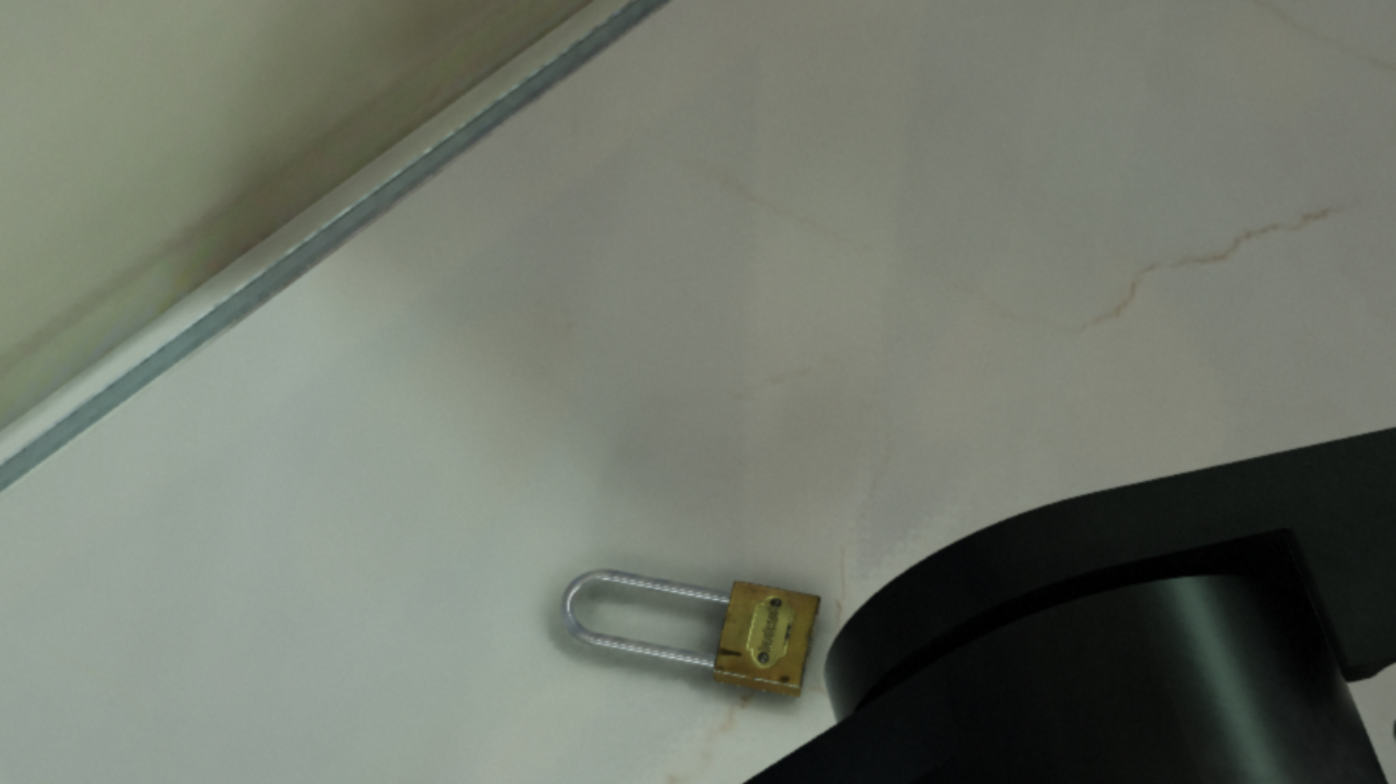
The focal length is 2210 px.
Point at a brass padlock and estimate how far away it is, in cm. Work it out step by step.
Location: (777, 632)
Edges: (561, 600), (812, 647)
Apparent span = sqrt((812 - 561)**2 + (647 - 600)**2) = 255 px
Physical span ~ 7.5 cm
Depth = focal length * physical span / apparent span = 2210 * 7.5 / 255 = 65.0 cm
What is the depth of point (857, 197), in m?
0.718
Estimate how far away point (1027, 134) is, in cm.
72.8
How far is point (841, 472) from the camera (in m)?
0.672
